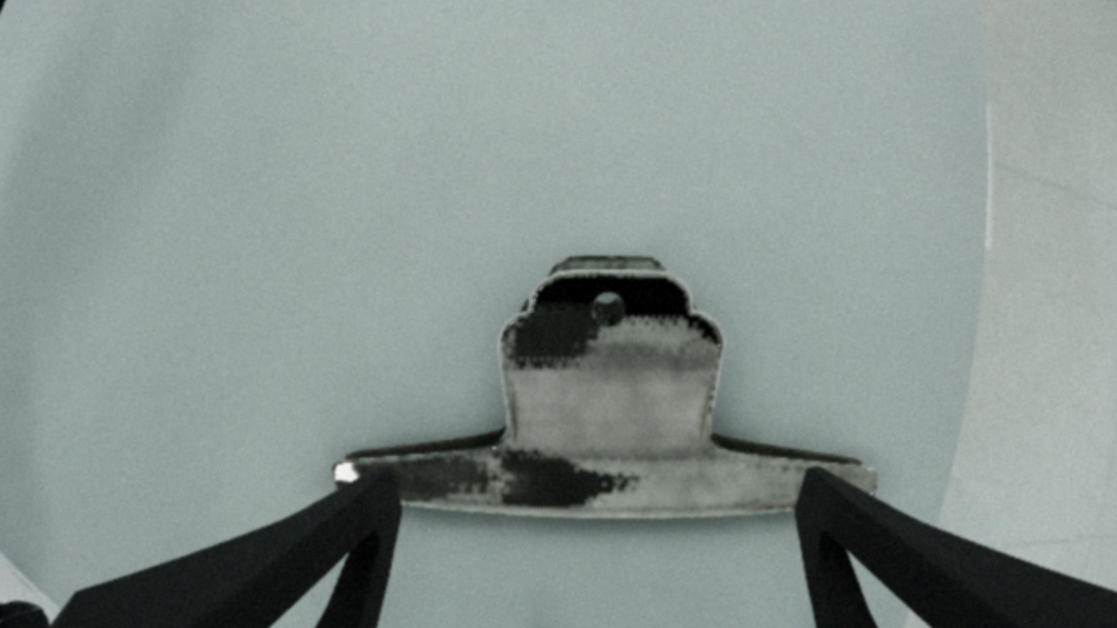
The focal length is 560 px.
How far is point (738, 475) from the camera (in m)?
0.154
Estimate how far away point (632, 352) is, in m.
0.138
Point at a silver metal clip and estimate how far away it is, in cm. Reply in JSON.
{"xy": [630, 440], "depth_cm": 15.1}
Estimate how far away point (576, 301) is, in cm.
13.4
